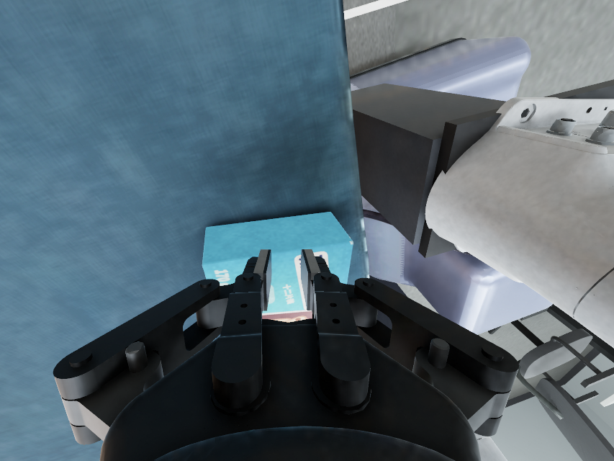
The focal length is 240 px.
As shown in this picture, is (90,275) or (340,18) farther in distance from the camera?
(90,275)

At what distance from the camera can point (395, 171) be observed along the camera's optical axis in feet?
1.090

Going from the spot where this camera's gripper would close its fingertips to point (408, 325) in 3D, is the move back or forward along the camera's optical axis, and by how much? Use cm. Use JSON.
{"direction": "back", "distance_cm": 6.3}

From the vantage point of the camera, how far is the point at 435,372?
0.256 ft

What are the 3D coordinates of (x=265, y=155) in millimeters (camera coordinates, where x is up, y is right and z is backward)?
(65, -38, -210)

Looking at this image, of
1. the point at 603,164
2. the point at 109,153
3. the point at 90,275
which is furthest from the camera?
the point at 90,275

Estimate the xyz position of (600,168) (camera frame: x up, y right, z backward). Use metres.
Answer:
(0.044, 0.207, -0.193)

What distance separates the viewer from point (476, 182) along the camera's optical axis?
0.804ft

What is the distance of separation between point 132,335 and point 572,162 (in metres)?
0.295

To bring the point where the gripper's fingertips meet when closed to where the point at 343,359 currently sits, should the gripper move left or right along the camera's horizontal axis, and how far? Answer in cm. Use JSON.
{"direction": "right", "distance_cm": 2.3}

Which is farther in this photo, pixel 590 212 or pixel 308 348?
pixel 590 212

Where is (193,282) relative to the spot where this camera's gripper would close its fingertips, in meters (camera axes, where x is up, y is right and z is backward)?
(-0.034, -0.115, -0.110)

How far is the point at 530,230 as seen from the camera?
0.209 metres

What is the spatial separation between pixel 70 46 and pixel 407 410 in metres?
0.240

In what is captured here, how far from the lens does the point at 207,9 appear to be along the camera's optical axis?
14.8cm

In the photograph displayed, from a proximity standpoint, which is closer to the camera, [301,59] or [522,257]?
[301,59]

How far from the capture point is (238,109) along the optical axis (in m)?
0.183

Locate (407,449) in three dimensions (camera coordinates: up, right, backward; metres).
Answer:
(-0.025, 0.011, -0.029)

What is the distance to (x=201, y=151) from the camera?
7.56 inches

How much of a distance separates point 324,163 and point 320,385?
199 mm

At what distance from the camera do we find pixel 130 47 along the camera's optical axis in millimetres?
145

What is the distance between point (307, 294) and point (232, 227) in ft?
0.421

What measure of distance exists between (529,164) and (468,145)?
0.052 m

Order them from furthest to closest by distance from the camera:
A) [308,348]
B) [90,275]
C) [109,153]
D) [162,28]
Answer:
[90,275]
[109,153]
[162,28]
[308,348]

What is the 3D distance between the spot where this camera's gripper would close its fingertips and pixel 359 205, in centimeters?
14.6

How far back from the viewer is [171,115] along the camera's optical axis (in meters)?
0.172

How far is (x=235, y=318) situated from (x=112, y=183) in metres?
0.184
